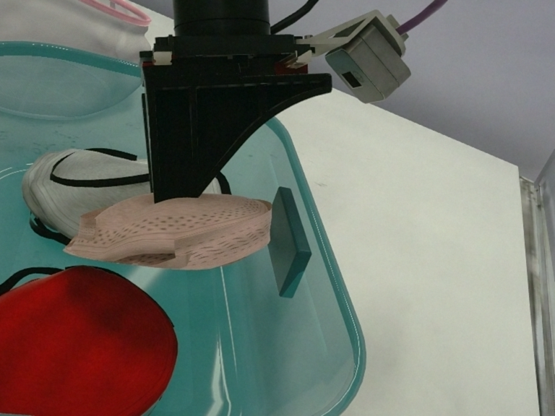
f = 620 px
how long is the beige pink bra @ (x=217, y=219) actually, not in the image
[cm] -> 10.4 centimetres.
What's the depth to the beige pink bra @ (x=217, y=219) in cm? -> The beige pink bra @ (x=217, y=219) sits about 33.1 centimetres away.
